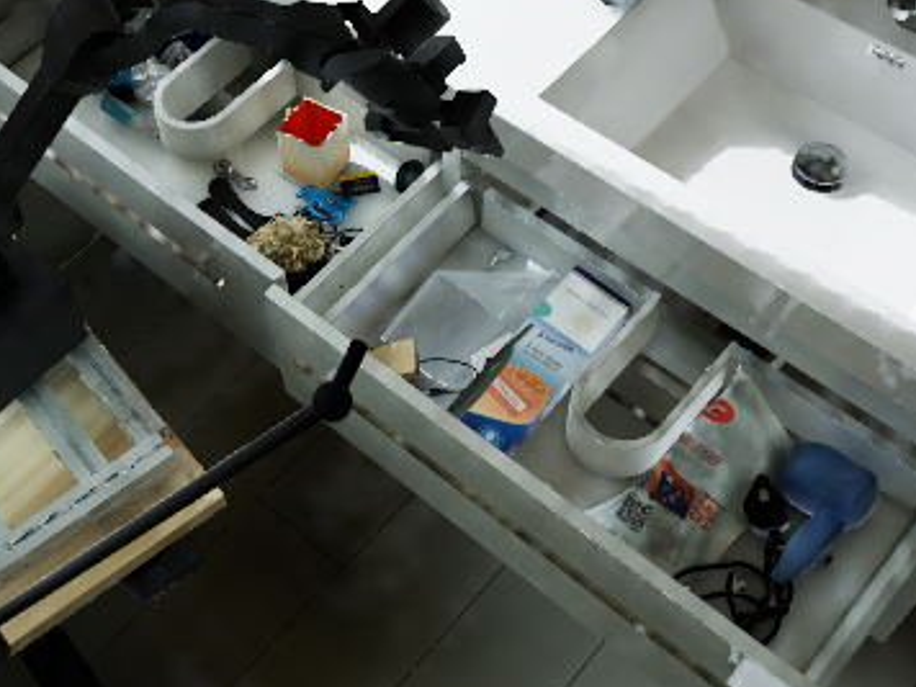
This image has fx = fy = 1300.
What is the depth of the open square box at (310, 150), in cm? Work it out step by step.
Physical size ≈ 11.1 cm
Opposite edges: (298, 179), (329, 107)
Apparent size = √((329 − 298)² + (179 − 107)²) = 78 px
Depth = focal length × physical size / apparent size = 1300 × 11.1 / 78 = 185.0 cm
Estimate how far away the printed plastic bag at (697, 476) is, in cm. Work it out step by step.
Physical size ≈ 11.8 cm
Opposite edges: (671, 449), (745, 527)
Apparent size = √((745 − 671)² + (527 − 449)²) = 108 px
Depth = focal length × physical size / apparent size = 1300 × 11.8 / 108 = 142.0 cm
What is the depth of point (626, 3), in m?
1.607
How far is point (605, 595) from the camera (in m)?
1.315
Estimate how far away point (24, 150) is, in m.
1.277
